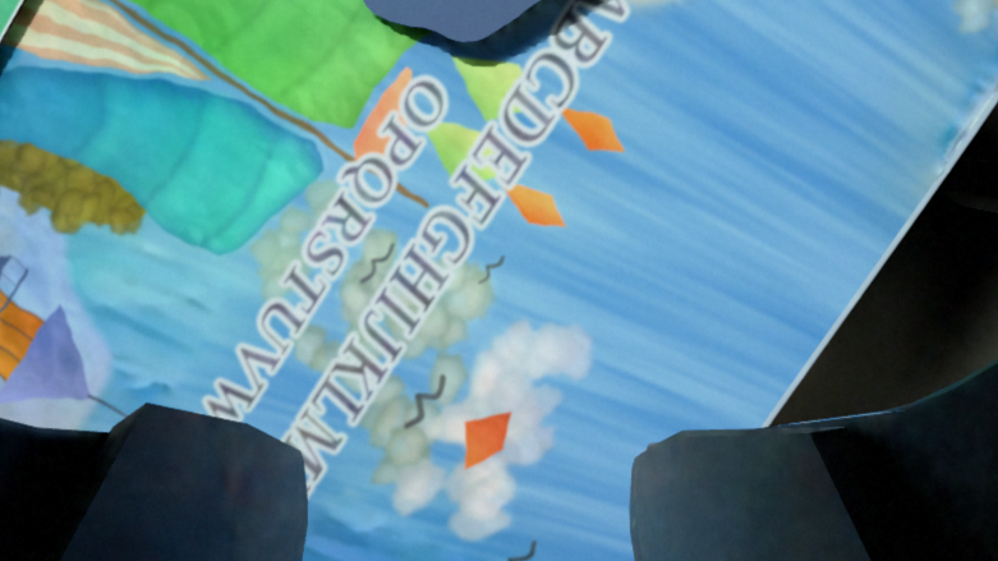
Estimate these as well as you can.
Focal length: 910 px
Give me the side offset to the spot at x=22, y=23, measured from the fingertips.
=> left 5.4 in
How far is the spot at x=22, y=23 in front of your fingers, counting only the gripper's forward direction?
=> ~7.6 in
